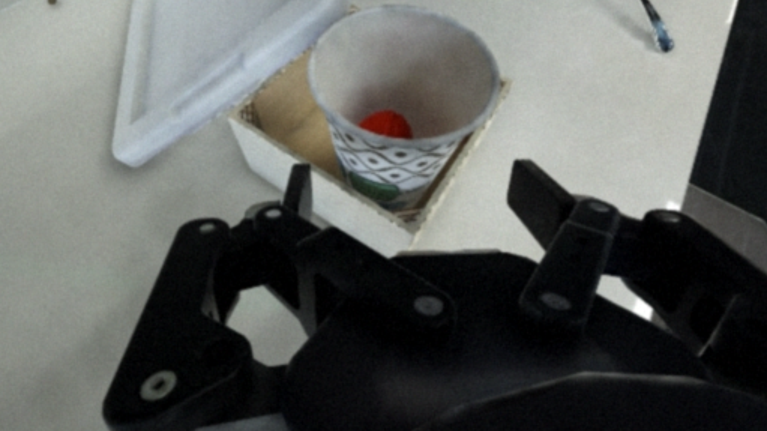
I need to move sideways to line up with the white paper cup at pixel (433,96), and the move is 3cm right.
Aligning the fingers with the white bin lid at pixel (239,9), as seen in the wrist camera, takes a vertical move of 6cm up.
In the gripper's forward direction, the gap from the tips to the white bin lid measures 12cm.
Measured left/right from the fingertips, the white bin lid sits 9cm left.
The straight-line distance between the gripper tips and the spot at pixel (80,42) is 34cm.
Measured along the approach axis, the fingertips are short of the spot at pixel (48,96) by 16cm.
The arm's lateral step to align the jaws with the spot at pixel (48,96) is 27cm left.
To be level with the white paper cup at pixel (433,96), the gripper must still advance 7cm.
